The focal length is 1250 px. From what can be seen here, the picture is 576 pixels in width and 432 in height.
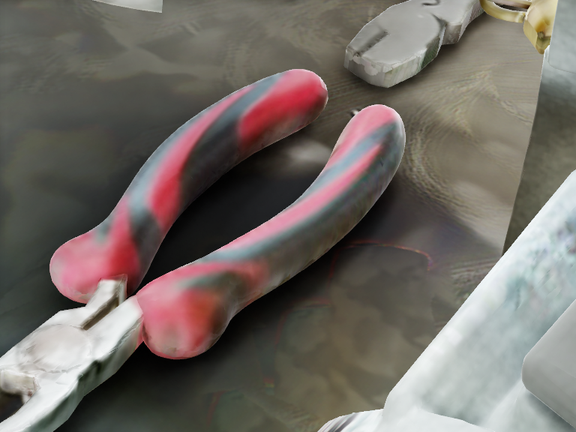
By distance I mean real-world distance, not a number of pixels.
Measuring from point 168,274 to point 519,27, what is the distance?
21.8cm

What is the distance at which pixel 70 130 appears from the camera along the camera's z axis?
42.7 centimetres

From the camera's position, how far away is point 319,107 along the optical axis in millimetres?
433

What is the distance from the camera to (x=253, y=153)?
1.384ft

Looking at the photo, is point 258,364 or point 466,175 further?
point 466,175

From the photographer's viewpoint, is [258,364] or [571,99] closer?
[571,99]

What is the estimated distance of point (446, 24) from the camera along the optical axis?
480mm

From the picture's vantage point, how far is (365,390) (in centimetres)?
35.2

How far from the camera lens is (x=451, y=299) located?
383 mm

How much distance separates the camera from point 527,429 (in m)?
0.19

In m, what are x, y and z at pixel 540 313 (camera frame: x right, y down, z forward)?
(0.042, 0.016, 0.209)

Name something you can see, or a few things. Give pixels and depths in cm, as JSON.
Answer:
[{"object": "pliers", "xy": [406, 40], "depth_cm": 46.8}]

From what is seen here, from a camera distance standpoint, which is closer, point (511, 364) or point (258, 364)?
point (511, 364)

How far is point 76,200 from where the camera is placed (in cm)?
40.1

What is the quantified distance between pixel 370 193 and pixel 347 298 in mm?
37

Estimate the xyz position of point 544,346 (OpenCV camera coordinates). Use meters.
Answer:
(0.039, 0.020, 0.191)

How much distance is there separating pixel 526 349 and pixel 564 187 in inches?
1.22
